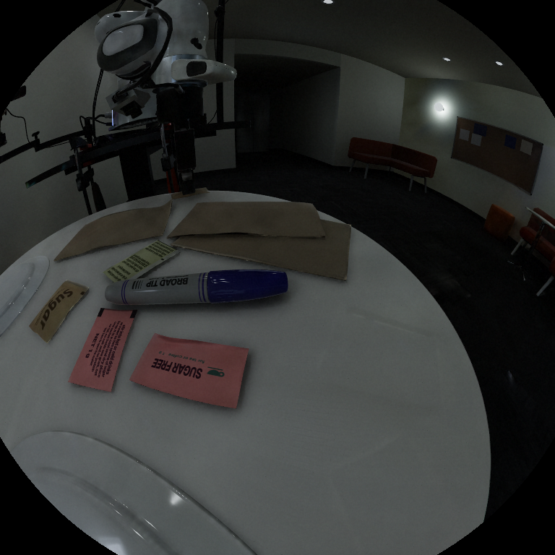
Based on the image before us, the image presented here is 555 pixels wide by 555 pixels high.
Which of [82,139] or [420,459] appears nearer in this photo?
[420,459]

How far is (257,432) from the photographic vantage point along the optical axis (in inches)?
3.18

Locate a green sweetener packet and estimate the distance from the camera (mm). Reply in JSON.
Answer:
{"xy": [143, 261], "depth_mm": 174}

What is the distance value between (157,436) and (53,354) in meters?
0.108

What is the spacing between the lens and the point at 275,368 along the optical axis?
0.108 metres

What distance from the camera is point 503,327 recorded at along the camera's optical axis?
0.938 m

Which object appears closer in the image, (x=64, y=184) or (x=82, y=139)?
(x=82, y=139)

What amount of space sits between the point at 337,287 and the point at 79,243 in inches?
12.55

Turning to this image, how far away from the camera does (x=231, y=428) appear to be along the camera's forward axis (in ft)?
0.267

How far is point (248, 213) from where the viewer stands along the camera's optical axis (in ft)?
0.828

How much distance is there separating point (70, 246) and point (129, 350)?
0.231 m

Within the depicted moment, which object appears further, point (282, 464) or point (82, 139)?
point (82, 139)

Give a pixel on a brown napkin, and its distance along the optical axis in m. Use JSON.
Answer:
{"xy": [150, 217], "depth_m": 0.256}

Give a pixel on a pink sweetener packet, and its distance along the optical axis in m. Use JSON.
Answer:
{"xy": [184, 370], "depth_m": 0.099}

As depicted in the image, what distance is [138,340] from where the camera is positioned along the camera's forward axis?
114 millimetres

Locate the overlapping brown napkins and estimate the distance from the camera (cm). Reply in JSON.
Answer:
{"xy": [230, 220], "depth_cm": 23.5}

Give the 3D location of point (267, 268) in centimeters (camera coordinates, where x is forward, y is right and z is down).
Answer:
(17.6, -0.8, -0.7)

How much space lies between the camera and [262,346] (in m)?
0.119

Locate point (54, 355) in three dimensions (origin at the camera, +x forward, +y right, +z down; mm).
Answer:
(91, -158, 56)

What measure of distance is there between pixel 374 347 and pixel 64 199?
6.657ft

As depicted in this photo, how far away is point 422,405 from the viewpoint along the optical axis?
0.280ft
